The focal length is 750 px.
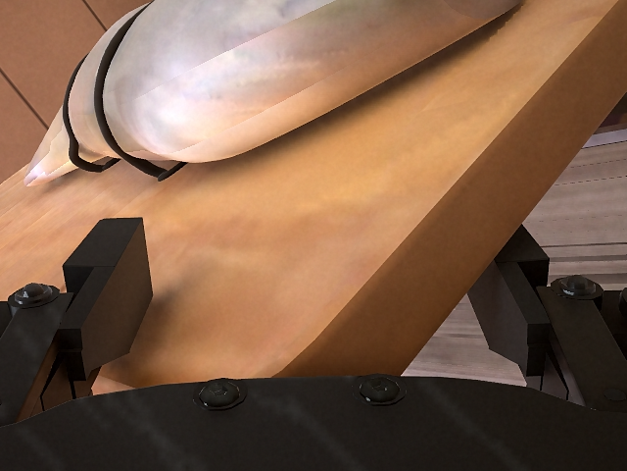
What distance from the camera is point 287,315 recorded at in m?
0.097

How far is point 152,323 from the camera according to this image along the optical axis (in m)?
0.123

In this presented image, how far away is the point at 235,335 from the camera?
101 millimetres

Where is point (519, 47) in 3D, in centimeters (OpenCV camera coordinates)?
(3.6, -3.3, 13.3)

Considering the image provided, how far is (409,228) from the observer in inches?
3.89

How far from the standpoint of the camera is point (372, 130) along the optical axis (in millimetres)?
141

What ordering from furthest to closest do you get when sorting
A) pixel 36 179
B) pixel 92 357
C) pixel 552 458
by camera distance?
1. pixel 36 179
2. pixel 92 357
3. pixel 552 458

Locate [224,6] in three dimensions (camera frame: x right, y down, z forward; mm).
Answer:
(-18, -46, 153)

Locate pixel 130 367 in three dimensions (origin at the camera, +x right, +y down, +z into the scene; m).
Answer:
(-0.027, 0.020, 0.113)

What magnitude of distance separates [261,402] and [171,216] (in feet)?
0.361

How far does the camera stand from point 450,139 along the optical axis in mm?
115

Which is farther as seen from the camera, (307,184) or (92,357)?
(307,184)

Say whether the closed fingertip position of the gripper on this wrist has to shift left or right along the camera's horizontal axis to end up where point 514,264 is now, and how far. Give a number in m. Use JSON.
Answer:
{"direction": "right", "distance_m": 0.030}

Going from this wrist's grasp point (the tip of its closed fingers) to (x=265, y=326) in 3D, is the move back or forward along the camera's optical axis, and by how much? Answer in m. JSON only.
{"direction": "back", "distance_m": 0.030}

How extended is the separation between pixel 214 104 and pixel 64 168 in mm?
189

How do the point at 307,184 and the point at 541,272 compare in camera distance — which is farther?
the point at 307,184

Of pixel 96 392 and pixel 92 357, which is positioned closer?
pixel 92 357

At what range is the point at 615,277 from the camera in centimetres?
21.9

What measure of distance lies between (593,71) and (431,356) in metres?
0.205

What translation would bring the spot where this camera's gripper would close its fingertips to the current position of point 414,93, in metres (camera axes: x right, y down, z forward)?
(0.020, -0.032, 0.018)

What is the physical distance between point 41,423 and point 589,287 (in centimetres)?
6.9

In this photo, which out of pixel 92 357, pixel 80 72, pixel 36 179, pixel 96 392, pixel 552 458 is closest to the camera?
pixel 552 458

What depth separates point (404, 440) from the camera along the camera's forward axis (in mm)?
64

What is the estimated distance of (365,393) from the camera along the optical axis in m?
0.070

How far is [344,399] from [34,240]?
0.208m

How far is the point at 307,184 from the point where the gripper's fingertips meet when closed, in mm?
17
